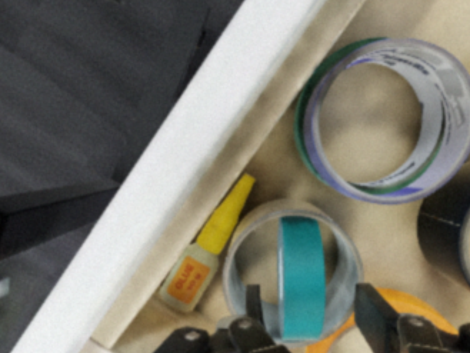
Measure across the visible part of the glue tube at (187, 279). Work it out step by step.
Actual span ≈ 4.6 cm
Opposite edges: (172, 305), (206, 250)
Span in the image = √((206 - 172)² + (305 - 250)²) = 65 px
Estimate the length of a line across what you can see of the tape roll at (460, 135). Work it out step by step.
Actual span ≈ 8.3 cm
Opposite edges: (390, 38), (390, 204)
Span in the image = 204 - 38 = 166 px
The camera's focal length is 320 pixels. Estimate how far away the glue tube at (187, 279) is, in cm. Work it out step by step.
Depth = focal length · actual span / span in the image = 320 · 4.6 / 65 = 22.6 cm
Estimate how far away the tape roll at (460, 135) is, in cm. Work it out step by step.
Depth = focal length · actual span / span in the image = 320 · 8.3 / 166 = 16.0 cm
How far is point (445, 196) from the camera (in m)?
0.197
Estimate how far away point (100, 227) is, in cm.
12.1
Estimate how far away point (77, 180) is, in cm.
95.8
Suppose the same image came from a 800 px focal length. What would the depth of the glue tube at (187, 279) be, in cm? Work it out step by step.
Depth = focal length · actual span / span in the image = 800 · 4.6 / 65 = 56.6 cm
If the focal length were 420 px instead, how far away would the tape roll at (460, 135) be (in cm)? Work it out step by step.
Depth = focal length · actual span / span in the image = 420 · 8.3 / 166 = 21.0 cm
